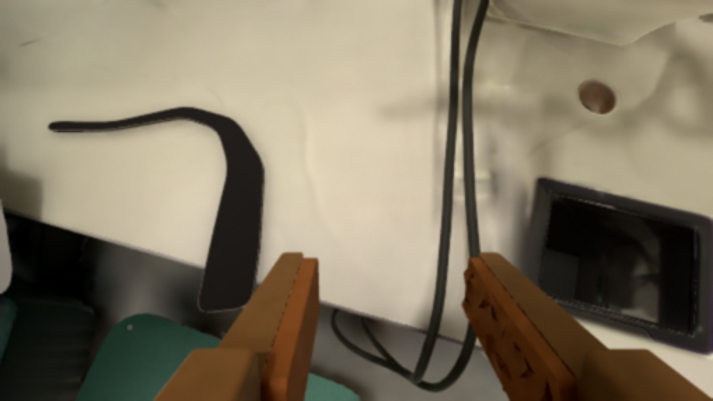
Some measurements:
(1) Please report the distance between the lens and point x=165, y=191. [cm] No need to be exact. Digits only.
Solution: 20
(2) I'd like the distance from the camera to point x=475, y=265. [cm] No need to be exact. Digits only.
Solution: 7
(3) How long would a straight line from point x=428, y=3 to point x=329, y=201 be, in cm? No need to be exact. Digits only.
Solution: 14
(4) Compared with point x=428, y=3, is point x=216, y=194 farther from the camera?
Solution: no
